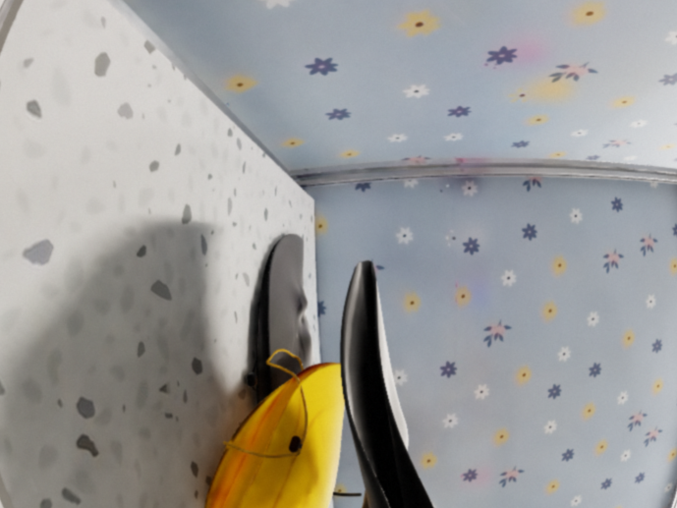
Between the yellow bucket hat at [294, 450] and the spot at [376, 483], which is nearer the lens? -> the spot at [376, 483]
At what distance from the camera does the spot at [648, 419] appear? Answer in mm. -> 639 mm
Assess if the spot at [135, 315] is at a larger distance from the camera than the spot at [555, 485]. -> no
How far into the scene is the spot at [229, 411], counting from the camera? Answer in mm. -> 341 mm
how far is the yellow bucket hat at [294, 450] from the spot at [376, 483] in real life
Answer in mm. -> 241 mm
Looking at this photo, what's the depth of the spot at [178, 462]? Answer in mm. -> 238 mm
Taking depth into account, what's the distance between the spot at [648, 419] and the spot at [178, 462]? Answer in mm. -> 1075 mm
